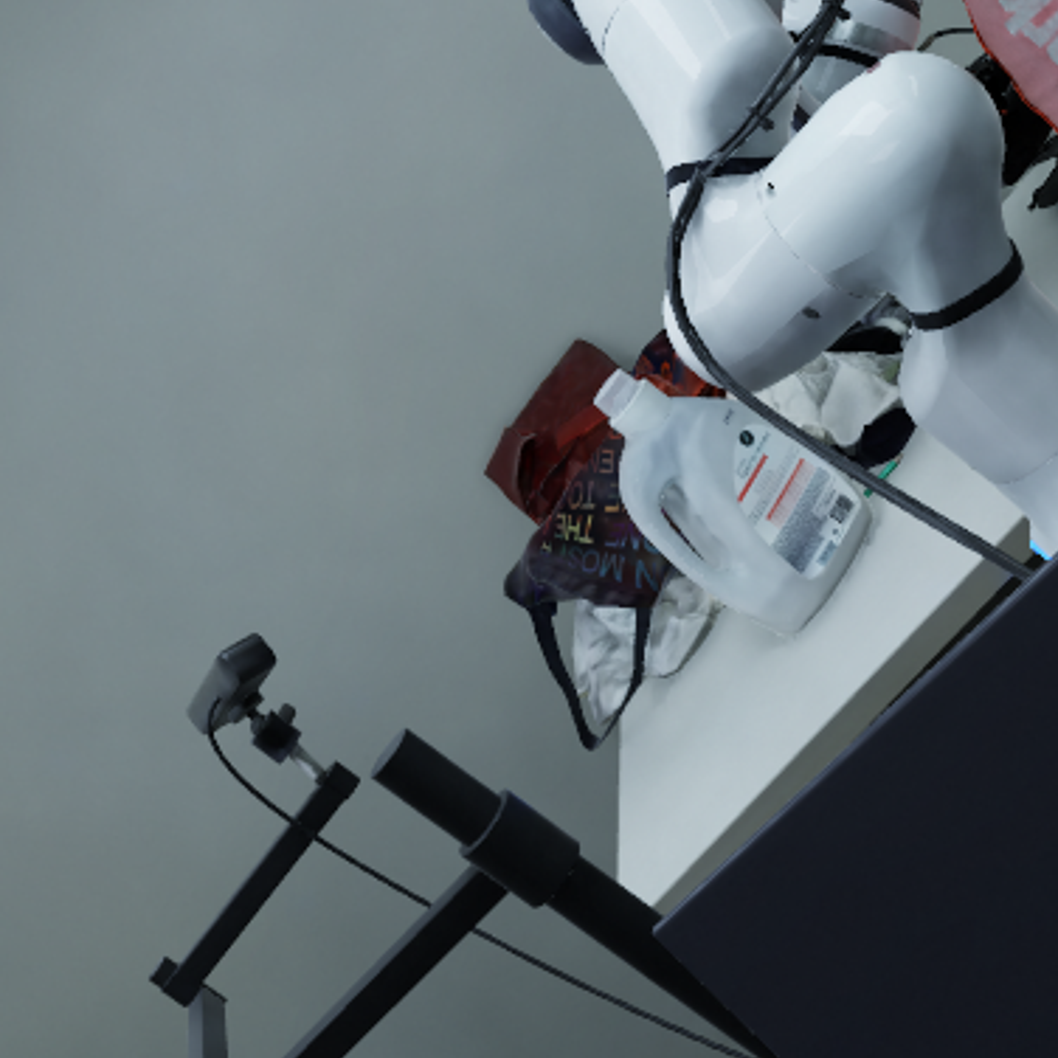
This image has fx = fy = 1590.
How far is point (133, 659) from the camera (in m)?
2.29
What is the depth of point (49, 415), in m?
2.19
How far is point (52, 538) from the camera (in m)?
2.25
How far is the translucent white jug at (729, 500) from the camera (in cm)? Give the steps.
Actual size ≈ 27.8 cm
Opposite edges: (611, 419), (840, 577)
Apparent size = √((840 - 611)² + (577 - 419)²) = 278 px
Distance = focal length × actual size / apparent size = 1590 × 27.8 / 278 = 159.0 cm
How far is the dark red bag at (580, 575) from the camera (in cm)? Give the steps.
Actual size ≈ 16.8 cm
Opposite edges: (529, 543), (649, 619)
Apparent size = √((649 - 529)² + (619 - 543)²) = 142 px
Distance = focal length × actual size / apparent size = 1590 × 16.8 / 142 = 188.1 cm
